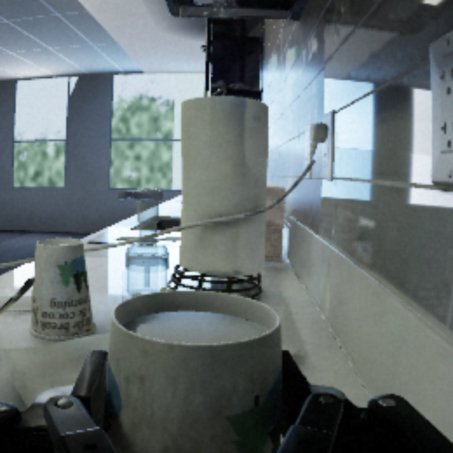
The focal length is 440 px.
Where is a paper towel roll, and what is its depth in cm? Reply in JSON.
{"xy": [213, 189], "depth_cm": 68.4}
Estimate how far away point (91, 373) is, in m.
0.144
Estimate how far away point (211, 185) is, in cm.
68.4
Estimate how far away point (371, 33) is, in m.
0.447
